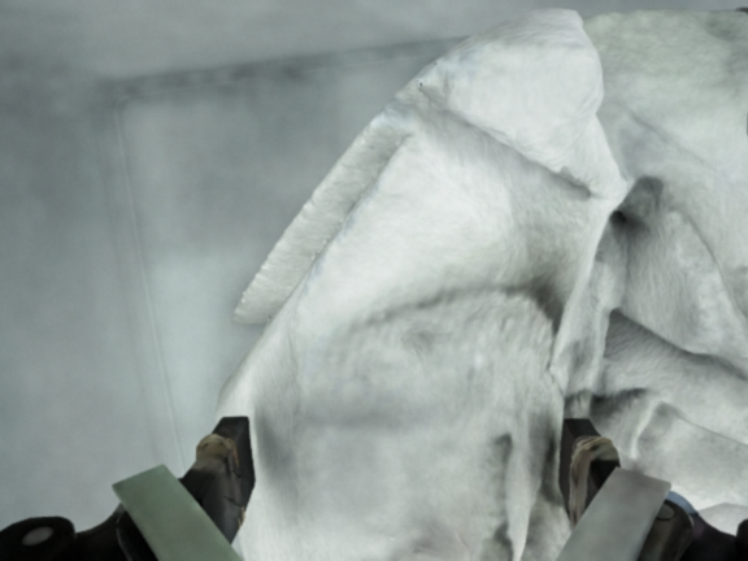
how far from the spot at pixel (252, 268) are the gripper tips right now
Tell me briefly.
Answer: 3.6 inches away.
If I want the jaws centered on the spot at pixel (348, 72) vertically in the wrist view, how far up or down do I go? Tell me briefly.
Answer: Target offset 4.1 inches up.
Where does the spot at pixel (601, 294) sit, left or right, with respect to the gripper? Tell me briefly.
Answer: Right!
Which direction, left or right, aligns the end effector with the spot at pixel (348, 72)? Tell me briefly.
Answer: left
As the gripper's camera sees it, which way, up or down, to aim at the spot at pixel (601, 294)? Tell me briefly.
Answer: It has to go up to point at the spot at pixel (601, 294).
